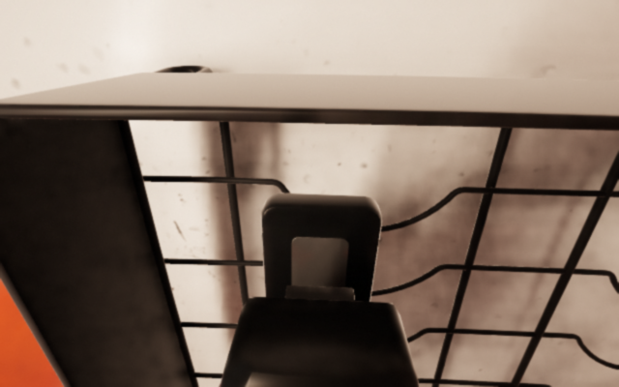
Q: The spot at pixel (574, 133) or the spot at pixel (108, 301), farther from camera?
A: spot at pixel (574, 133)
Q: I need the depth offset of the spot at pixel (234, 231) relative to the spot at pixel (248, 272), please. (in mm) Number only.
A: -43
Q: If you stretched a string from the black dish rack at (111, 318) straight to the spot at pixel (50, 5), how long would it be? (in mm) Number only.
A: 110
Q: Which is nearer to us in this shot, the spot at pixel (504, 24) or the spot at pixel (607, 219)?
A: spot at pixel (504, 24)
